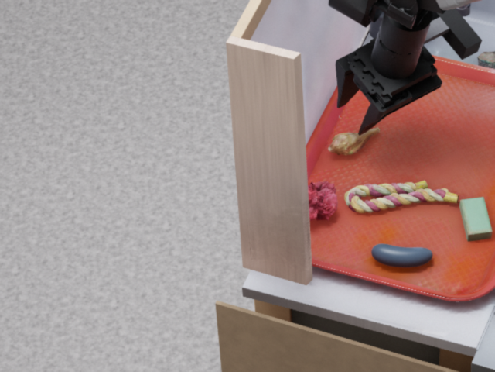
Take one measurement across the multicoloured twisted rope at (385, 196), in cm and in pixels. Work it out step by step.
Actual size ≈ 13.7 cm
Edges: (344, 199), (453, 193)
Apparent size = √((453 − 344)² + (199 − 193)²) = 109 px
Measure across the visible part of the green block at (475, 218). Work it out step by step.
Actual size ≈ 3.3 cm
Edges: (463, 221), (488, 216)
Apparent size = √((488 − 463)² + (221 − 216)²) = 25 px
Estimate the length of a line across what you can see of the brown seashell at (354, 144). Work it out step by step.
Actual size ≈ 2.7 cm
Edges: (352, 132), (356, 152)
Apparent size = √((356 − 352)² + (152 − 132)²) = 20 px
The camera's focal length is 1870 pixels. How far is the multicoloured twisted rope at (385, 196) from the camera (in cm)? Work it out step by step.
Distance from the camera = focal length × actual size ÷ apparent size = 1870 × 13.7 ÷ 109 = 235.0 cm
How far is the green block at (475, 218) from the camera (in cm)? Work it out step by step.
Distance from the camera = focal length × actual size ÷ apparent size = 1870 × 3.3 ÷ 25 = 246.8 cm
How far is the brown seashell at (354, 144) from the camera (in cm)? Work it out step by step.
Distance from the camera = focal length × actual size ÷ apparent size = 1870 × 2.7 ÷ 20 = 252.4 cm
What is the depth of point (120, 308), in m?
3.249
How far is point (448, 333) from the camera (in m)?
2.222
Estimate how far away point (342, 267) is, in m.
2.275
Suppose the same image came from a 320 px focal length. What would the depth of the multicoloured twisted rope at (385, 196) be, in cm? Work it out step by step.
Distance from the camera = focal length × actual size ÷ apparent size = 320 × 13.7 ÷ 109 = 40.2 cm
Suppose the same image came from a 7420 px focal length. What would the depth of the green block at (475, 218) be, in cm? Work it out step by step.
Distance from the camera = focal length × actual size ÷ apparent size = 7420 × 3.3 ÷ 25 = 979.4 cm
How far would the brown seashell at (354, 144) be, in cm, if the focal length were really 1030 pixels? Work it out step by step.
Distance from the camera = focal length × actual size ÷ apparent size = 1030 × 2.7 ÷ 20 = 139.1 cm
